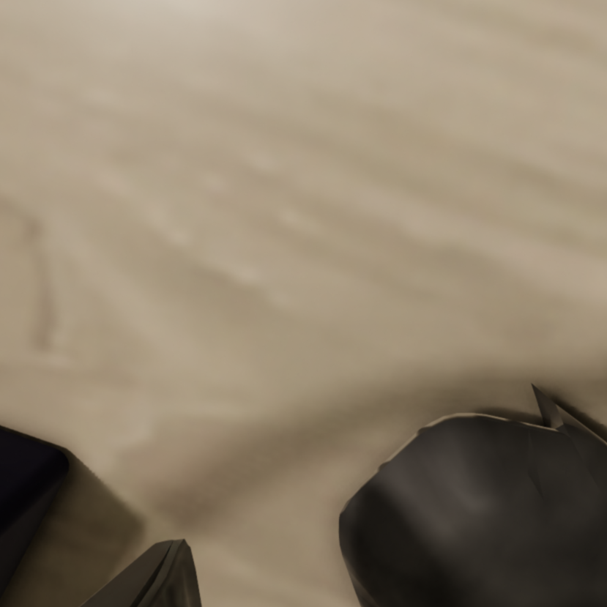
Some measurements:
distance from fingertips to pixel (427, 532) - 5.3 centimetres
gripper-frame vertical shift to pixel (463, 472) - Down 2.1 centimetres
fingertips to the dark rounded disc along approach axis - 4.2 centimetres
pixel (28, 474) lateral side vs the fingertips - Left
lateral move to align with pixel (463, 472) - Left 0.7 centimetres
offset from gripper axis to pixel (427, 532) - Left 1.3 centimetres and down 3.0 centimetres
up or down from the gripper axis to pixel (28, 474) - Down
